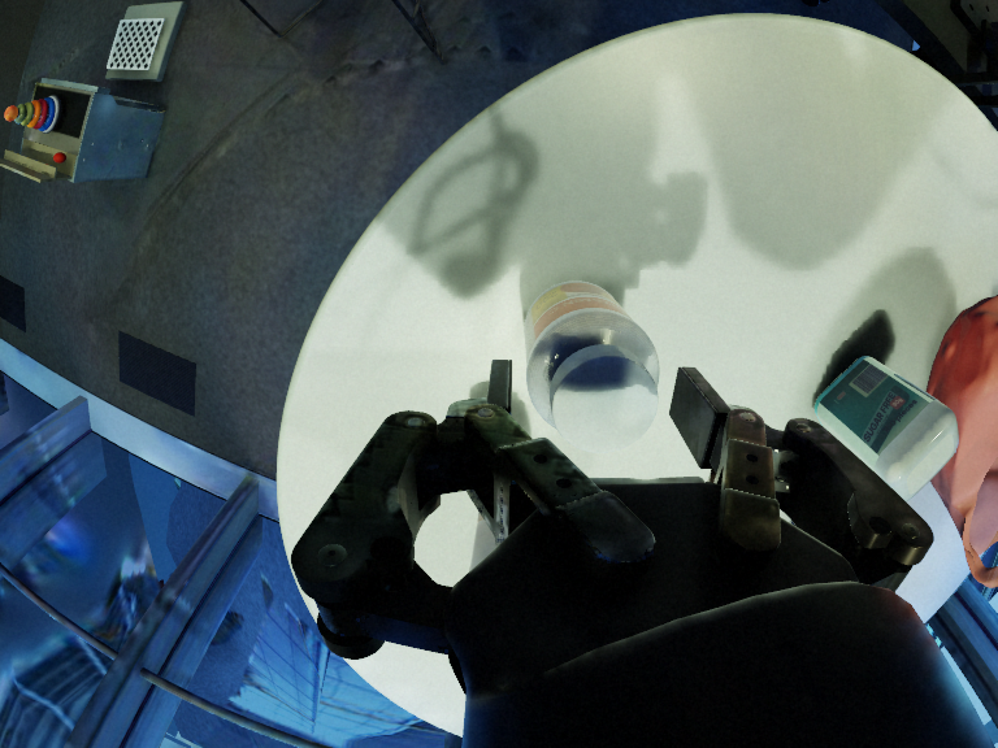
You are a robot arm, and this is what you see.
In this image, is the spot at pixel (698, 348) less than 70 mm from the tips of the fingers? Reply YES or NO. NO.
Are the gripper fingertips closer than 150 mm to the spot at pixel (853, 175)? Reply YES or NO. NO.
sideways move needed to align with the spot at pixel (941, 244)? 287 mm right.
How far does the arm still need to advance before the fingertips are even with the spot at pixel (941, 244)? 83 mm.
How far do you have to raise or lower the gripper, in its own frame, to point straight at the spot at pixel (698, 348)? 17 mm down.
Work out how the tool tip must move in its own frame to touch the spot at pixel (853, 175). 181 mm right, 101 mm up, 85 mm forward.
